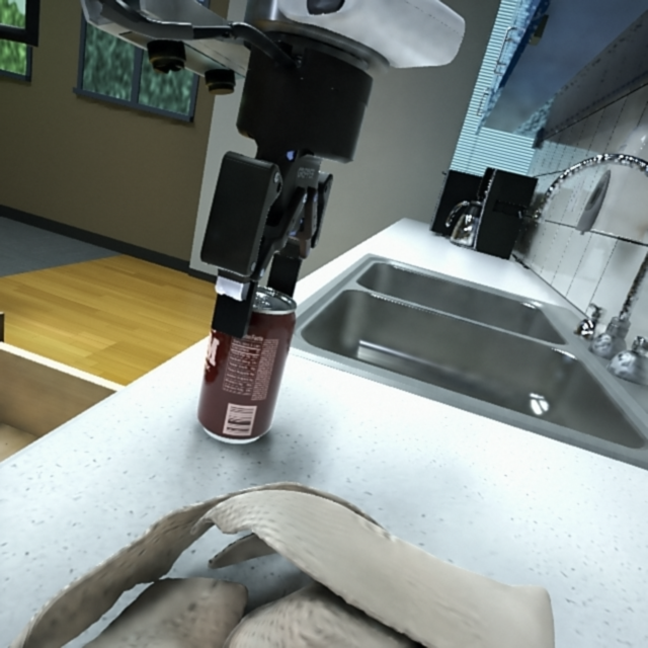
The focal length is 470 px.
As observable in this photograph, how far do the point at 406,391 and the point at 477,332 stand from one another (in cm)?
41.6

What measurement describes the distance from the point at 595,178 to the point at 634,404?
1.086m

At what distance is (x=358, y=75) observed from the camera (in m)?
0.258

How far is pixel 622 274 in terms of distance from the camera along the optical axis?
1059 mm

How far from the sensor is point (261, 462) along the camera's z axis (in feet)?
1.069

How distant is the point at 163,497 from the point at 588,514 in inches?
12.32

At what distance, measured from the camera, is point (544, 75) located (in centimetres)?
148.6

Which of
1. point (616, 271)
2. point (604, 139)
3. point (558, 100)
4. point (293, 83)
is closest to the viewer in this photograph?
point (293, 83)

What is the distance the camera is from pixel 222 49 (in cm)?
27.9

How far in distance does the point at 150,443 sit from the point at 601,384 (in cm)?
65.2

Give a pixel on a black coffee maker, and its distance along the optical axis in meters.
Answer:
(510, 208), 2.032 meters

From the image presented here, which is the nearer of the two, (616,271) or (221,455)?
(221,455)

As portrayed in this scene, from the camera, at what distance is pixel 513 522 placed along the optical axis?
32.9 cm

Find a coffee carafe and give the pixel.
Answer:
(472, 216)

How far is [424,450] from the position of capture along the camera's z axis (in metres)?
0.393

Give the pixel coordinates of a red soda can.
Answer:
[239,412]

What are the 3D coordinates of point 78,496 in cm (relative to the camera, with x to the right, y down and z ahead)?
(-13.5, 9.5, 25.9)

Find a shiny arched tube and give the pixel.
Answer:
(596, 160)

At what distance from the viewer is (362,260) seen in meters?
1.158

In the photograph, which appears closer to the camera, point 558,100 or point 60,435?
point 60,435

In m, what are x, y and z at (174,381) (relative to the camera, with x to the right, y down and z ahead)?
(-0.128, 0.049, 0.401)
